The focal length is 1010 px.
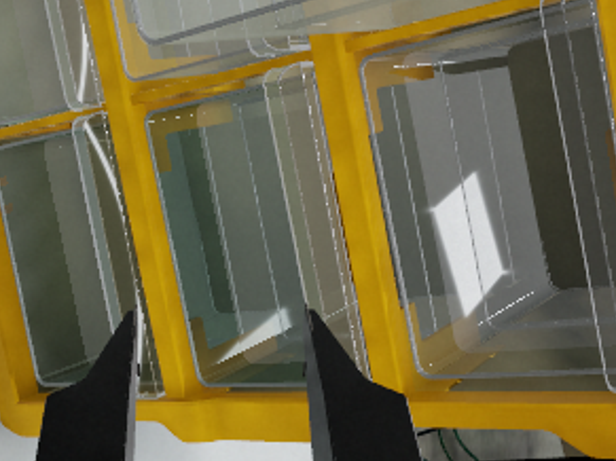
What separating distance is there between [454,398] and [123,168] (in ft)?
0.503

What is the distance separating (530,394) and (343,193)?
3.45 inches

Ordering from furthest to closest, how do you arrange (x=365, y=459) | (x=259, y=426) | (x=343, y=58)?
1. (x=259, y=426)
2. (x=343, y=58)
3. (x=365, y=459)

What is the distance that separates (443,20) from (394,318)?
0.099 meters

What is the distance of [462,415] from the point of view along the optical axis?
0.328 meters

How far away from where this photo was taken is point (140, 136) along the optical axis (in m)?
0.388

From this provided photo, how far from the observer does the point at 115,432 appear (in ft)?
0.468

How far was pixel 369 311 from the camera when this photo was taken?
34.6 cm

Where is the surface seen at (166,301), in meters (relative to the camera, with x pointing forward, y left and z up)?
(0.392, 0.056, -0.028)

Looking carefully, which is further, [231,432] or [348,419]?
[231,432]

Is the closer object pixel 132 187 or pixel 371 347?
pixel 371 347

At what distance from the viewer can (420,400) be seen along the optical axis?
339mm

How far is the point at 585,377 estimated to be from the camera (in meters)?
0.340

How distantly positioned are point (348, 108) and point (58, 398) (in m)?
0.204

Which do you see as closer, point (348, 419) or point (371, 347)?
point (348, 419)

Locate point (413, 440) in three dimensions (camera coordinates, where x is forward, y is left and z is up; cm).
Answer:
(14.6, -1.5, -3.0)

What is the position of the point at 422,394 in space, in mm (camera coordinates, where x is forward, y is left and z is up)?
(347, -38, -55)

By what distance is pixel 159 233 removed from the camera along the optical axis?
1.284 feet

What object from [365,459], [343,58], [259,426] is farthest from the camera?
[259,426]

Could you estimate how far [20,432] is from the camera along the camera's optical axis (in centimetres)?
44.3

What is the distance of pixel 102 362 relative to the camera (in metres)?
0.160

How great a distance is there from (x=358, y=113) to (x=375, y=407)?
0.196 m
